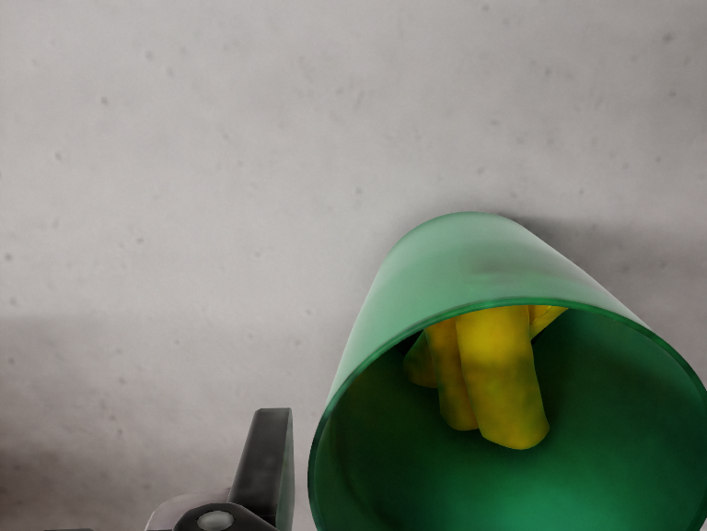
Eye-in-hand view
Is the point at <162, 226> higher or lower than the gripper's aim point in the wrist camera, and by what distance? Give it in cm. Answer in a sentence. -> Aligning the fingers with the point at <162, 226>, as seen in the wrist camera, takes a vertical move of 2.8 centimeters up.
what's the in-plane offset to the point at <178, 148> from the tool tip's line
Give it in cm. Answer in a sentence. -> For the TCP to aim directly at the point at <178, 148>, the required in-plane correction is 7.7 centimeters left and 4.9 centimeters up.
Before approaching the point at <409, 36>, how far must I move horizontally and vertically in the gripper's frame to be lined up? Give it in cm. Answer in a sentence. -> In gripper coordinates, pointing the fingers straight at the point at <409, 36> calls for a shift of 1.8 centimeters left and 7.7 centimeters up.
